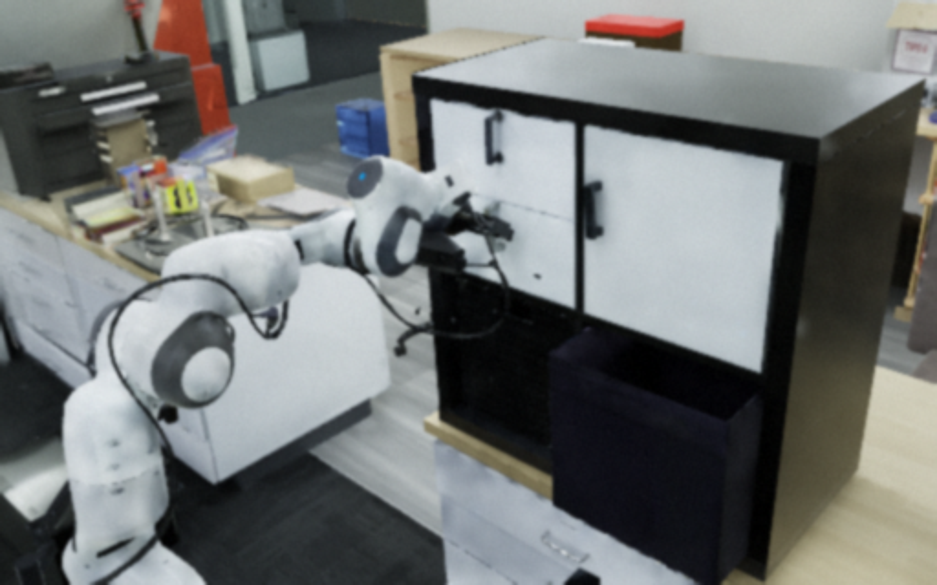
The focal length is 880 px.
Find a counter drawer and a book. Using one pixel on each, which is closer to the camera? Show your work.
Counter drawer: at (484, 538), depth ≈ 196.2 cm
Book: at (125, 220), depth ≈ 300.8 cm
Comparison: 196.2 < 300.8
Closer: counter drawer
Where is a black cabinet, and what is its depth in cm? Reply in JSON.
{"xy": [608, 192], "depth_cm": 140.1}
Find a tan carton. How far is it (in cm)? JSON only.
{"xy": [244, 187], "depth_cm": 326.2}
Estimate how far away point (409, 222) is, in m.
1.33
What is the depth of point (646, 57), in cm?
163.0
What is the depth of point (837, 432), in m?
1.54
